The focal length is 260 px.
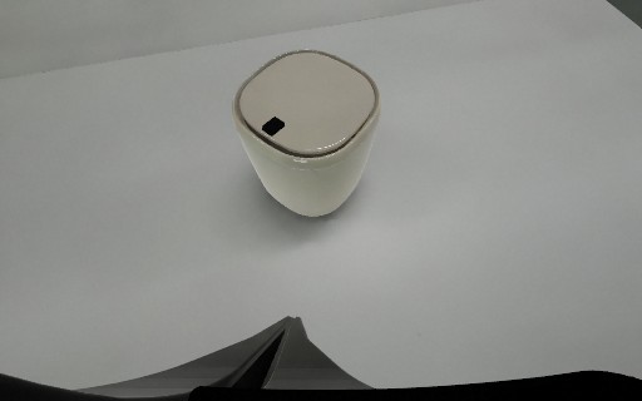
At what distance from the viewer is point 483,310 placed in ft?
0.96

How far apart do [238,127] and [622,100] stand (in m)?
0.61

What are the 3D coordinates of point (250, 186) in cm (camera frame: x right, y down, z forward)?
(-9.8, -2.0, 36.0)

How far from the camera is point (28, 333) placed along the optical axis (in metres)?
0.28

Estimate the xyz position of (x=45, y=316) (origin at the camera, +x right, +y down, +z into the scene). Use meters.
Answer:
(-0.307, 0.129, 0.289)

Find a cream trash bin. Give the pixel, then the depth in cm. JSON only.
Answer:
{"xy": [306, 134], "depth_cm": 22.1}

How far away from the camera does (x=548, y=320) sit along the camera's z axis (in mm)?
288

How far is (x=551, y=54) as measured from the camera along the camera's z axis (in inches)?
18.74

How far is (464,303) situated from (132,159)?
480mm

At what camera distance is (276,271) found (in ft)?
1.02

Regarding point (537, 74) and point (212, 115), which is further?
point (537, 74)

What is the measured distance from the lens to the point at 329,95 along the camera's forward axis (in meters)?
0.24

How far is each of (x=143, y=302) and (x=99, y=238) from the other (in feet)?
0.35

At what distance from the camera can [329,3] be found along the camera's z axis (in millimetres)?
548

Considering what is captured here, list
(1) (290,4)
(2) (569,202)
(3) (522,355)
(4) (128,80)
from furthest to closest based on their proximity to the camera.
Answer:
1. (1) (290,4)
2. (4) (128,80)
3. (2) (569,202)
4. (3) (522,355)

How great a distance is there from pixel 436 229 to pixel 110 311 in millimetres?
397

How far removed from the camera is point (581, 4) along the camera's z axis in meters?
0.54

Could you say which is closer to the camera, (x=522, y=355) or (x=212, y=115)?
(x=522, y=355)
